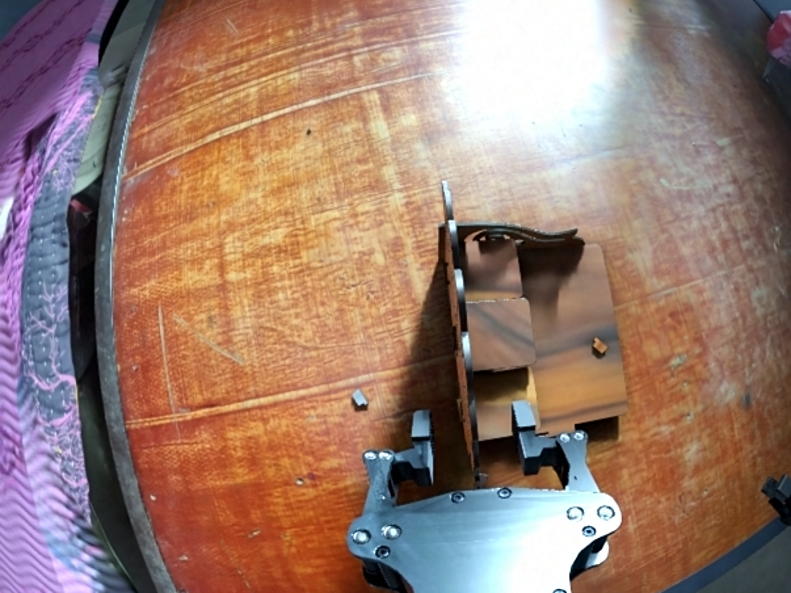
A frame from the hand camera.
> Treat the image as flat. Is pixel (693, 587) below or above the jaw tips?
Below
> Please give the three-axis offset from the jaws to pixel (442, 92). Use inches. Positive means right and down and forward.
(-0.4, -7.6, +14.9)
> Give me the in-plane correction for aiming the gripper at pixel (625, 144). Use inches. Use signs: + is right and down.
(+9.0, -5.3)
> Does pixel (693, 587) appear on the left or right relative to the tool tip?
right
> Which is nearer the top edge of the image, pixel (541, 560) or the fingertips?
The fingertips
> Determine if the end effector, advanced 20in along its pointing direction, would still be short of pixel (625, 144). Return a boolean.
False
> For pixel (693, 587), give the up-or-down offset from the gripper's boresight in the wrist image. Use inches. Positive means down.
+13.3
